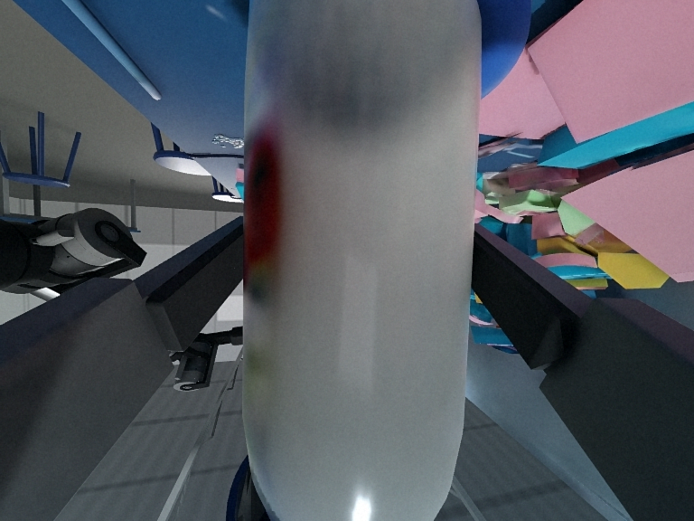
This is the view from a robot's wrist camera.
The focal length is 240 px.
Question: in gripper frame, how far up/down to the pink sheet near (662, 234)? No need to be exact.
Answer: Down 0.05 m.

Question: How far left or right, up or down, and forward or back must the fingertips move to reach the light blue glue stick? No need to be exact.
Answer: Left 0.13 m, up 0.08 m, forward 0.08 m.

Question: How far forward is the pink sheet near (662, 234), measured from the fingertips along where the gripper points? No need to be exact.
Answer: 0.15 m.

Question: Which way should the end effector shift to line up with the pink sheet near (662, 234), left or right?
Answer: Right.

